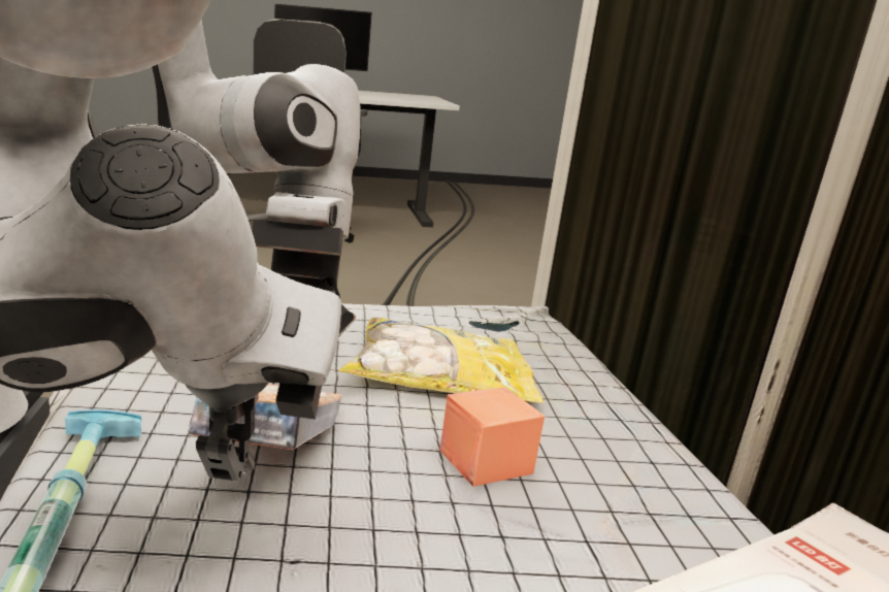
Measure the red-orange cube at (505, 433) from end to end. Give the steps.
Real size: about 10.5 cm
Endpoints: (440, 443), (542, 429)
Apparent size = sqrt((542 - 440)^2 + (443 - 429)^2) = 103 px
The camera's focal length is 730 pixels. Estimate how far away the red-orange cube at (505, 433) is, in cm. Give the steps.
Depth = focal length * real size / apparent size = 730 * 10.5 / 103 = 74.4 cm
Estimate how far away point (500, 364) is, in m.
0.91
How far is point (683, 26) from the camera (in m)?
1.25
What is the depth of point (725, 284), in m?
1.23
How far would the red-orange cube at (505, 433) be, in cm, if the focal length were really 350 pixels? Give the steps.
Depth = focal length * real size / apparent size = 350 * 10.5 / 103 = 35.7 cm
